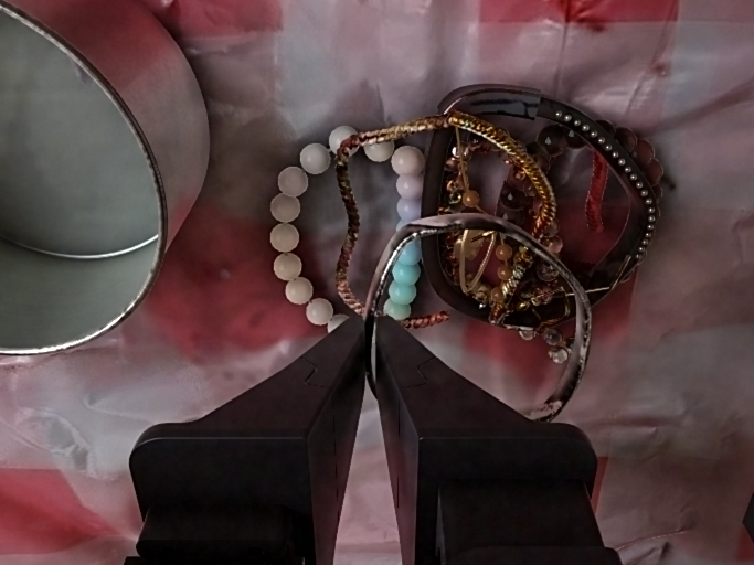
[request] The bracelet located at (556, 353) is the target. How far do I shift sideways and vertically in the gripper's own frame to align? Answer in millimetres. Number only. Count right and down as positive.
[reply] 61, 40
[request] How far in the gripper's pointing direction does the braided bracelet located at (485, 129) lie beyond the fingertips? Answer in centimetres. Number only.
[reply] 4.1
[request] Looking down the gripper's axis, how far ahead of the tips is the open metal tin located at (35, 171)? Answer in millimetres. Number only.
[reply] 56
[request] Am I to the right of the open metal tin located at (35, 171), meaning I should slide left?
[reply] Yep
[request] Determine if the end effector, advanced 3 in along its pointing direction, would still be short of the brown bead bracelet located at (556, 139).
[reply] Nope
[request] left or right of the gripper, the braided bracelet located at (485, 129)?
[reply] right
